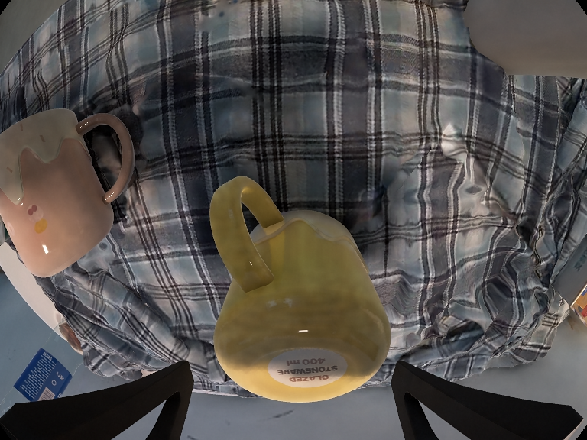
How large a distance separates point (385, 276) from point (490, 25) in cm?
19.1

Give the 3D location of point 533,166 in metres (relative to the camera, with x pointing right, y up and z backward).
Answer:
(0.207, 0.046, -0.137)

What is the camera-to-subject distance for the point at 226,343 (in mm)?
89

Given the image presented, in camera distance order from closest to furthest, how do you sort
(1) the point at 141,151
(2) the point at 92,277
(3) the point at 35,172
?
(3) the point at 35,172, (1) the point at 141,151, (2) the point at 92,277

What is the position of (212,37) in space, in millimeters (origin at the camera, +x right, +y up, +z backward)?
(-49, 111, -116)

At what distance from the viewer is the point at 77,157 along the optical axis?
0.11 meters

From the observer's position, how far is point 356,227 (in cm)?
16.2

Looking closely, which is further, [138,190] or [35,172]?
[138,190]

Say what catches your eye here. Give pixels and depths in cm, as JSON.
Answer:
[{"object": "pink mug", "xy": [52, 150], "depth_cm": 9.1}, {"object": "yellow mug", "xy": [306, 315], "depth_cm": 8.2}]

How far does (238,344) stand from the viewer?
0.283 ft

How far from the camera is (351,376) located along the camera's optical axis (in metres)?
0.09

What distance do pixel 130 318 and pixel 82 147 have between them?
0.16 m

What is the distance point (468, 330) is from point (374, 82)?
0.22 m

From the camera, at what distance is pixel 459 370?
0.19 metres

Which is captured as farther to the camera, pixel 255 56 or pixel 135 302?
pixel 135 302

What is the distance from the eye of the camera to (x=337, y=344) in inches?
3.25

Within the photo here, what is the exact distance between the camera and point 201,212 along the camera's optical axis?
163mm

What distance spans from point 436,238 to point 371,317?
0.12 meters
